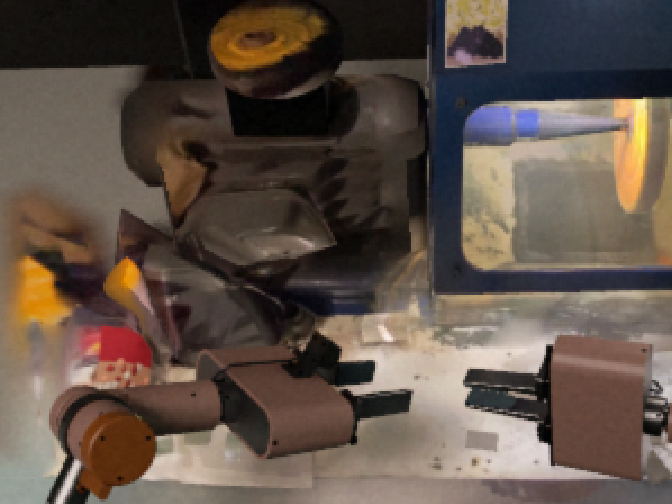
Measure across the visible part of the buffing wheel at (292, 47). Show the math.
Real size ~ 13.6 cm
Endpoints: (206, 47), (343, 47)
Apparent size = 343 - 206 = 137 px
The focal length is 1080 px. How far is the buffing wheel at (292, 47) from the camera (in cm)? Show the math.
Distance = focal length * real size / apparent size = 1080 * 13.6 / 137 = 107.2 cm
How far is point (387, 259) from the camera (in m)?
1.21
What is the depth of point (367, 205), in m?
1.14
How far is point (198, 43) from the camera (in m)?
1.44
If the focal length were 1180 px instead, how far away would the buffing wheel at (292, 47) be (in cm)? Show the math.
Distance = focal length * real size / apparent size = 1180 * 13.6 / 137 = 117.1 cm
